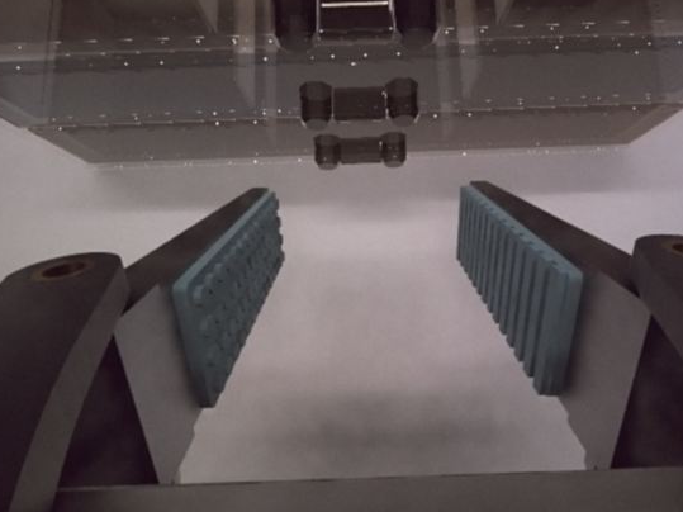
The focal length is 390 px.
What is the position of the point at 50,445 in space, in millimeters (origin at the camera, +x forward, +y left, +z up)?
(25, 17, -11)

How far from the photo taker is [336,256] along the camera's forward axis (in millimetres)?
159

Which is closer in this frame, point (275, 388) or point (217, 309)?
point (217, 309)

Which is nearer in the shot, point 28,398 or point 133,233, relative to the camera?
point 28,398

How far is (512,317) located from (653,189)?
0.135m

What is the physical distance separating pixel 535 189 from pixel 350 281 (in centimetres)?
8.7

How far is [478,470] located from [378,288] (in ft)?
0.253

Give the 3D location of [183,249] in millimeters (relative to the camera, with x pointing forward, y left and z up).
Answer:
(66, 26, 1)

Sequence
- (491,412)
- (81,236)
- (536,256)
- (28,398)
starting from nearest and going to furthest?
(28,398)
(536,256)
(491,412)
(81,236)

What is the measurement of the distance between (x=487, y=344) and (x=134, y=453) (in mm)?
131

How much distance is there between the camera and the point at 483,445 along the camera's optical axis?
0.144m

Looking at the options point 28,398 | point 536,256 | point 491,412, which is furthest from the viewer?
point 491,412

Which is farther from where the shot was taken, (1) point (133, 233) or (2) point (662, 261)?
(1) point (133, 233)

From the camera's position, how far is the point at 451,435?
5.73 inches

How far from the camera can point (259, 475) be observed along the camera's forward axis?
148mm

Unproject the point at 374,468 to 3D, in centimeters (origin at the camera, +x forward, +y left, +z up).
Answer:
(14.6, -1.3, -7.9)

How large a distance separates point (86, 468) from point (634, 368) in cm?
6.5

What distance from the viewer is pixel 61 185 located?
171mm

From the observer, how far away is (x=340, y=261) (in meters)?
0.158

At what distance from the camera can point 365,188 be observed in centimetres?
16.2

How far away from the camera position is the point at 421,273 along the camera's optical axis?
0.155 meters

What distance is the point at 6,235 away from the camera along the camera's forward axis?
6.66 inches

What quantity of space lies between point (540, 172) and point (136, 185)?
0.170 m
